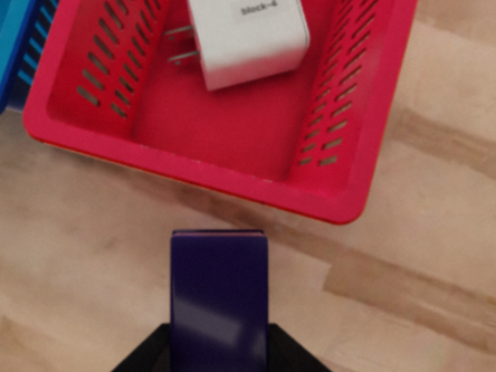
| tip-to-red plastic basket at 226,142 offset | Right: 0.5cm / up: 6.6cm / forward: 6.1cm |
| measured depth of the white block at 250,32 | 12.2cm |
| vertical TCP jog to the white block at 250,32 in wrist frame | Up: 11.2cm |
